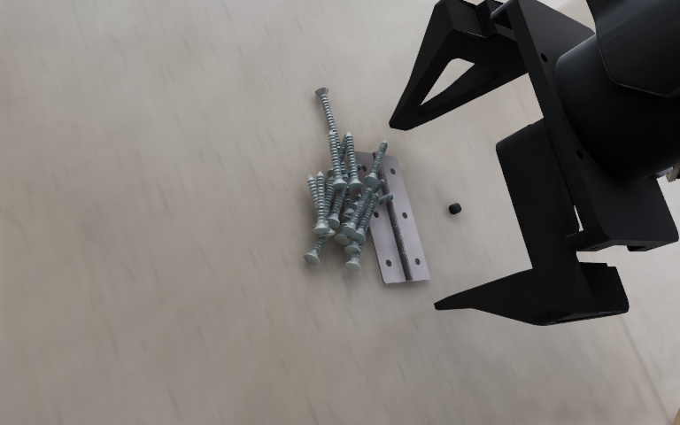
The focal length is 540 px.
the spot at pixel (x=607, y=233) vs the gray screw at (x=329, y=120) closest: The spot at pixel (x=607, y=233).
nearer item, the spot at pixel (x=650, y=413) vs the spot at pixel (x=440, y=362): The spot at pixel (x=440, y=362).
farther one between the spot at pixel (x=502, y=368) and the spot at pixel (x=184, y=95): The spot at pixel (x=502, y=368).
